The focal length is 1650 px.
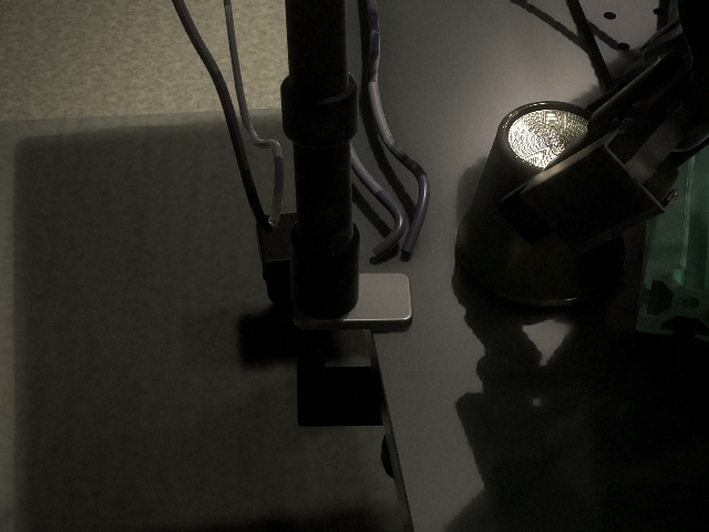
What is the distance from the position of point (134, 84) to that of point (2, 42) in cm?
19.7

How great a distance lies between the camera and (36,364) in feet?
5.535

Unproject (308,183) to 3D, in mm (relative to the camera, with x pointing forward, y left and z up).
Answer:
(628, 18, 31)

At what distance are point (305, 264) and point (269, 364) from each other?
1.042 metres

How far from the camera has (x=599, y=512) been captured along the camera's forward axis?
0.610m

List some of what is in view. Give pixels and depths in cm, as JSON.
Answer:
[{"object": "cord", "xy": [387, 141], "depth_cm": 74.1}]

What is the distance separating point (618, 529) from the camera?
605 millimetres

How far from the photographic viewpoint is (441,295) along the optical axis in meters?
0.689

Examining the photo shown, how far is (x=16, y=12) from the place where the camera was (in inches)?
84.30

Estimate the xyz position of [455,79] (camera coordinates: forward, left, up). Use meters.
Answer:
(0.794, -0.049, 0.090)

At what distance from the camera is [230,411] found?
1.639m

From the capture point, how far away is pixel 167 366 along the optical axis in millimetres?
1684

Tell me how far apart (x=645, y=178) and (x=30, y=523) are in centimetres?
109.0

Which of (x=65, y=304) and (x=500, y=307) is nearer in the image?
(x=500, y=307)

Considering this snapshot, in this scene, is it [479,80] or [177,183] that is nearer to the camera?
[479,80]

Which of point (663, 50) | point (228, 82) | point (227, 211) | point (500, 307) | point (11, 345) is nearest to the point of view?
point (663, 50)

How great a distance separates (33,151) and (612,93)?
1355mm

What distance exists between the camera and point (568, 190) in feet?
1.922
